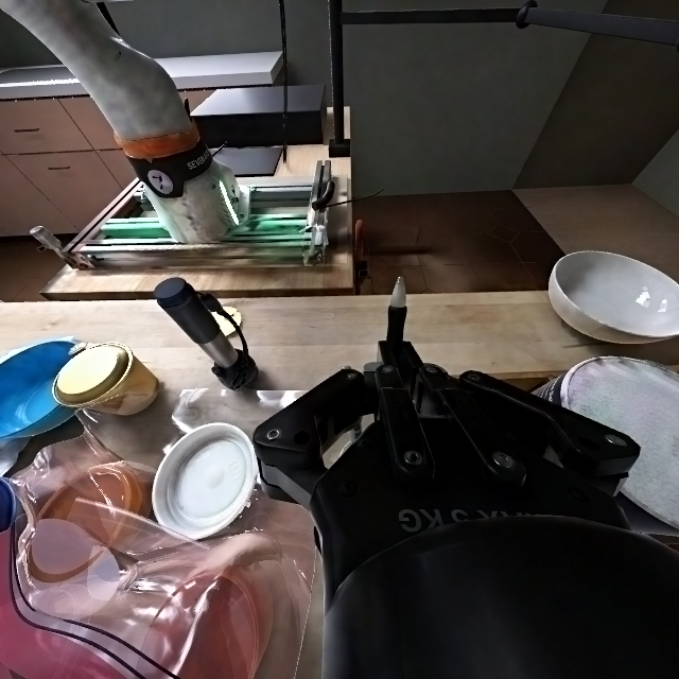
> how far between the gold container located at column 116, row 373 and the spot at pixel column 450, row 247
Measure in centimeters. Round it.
They're about 206 cm apart.
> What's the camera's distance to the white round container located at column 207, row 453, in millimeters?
Maybe 259 mm.
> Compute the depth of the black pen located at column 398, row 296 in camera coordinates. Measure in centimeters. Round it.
About 15 cm from the camera.
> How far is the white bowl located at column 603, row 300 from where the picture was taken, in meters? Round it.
0.35 m or so.
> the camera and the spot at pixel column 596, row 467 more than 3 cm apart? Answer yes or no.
Yes.
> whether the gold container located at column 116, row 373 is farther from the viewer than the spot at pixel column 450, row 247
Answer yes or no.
No.
